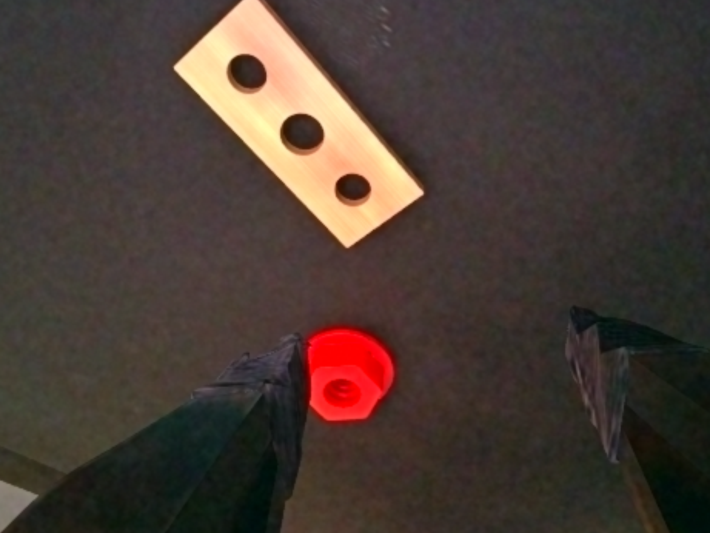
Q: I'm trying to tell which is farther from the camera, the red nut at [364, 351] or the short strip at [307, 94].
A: The red nut
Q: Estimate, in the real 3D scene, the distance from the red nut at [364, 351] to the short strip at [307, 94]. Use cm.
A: 8.9 cm
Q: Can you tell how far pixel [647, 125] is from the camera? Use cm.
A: 20.0 cm
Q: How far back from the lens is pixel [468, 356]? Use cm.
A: 24.7 cm
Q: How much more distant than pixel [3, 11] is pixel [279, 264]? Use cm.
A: 3.6 cm
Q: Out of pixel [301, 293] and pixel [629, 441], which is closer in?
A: Pixel [629, 441]
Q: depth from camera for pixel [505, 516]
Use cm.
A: 28.9 cm
